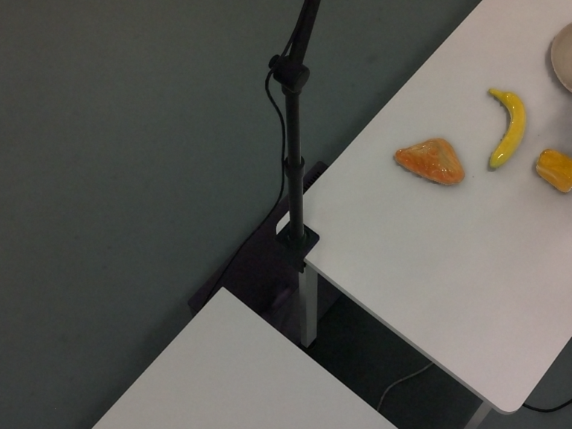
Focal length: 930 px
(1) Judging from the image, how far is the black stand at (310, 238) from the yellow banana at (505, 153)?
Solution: around 0.45 m
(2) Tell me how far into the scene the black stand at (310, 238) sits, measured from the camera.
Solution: around 1.90 m
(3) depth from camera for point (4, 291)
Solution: around 2.73 m
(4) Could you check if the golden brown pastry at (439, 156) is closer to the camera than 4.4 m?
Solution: yes
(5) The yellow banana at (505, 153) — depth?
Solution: around 1.95 m
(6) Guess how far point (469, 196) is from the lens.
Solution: around 1.94 m
